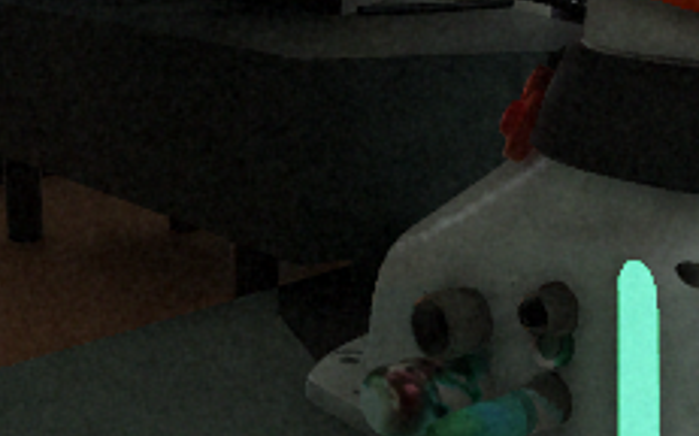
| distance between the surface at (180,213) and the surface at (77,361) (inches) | 5.3 |
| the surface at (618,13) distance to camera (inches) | 14.7 |
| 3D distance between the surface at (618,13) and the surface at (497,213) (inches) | 3.0 |
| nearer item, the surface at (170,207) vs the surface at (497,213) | surface at (497,213) |
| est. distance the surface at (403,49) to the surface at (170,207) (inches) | 5.7 |
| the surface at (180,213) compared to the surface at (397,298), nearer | surface at (397,298) |
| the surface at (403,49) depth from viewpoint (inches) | 22.6 |
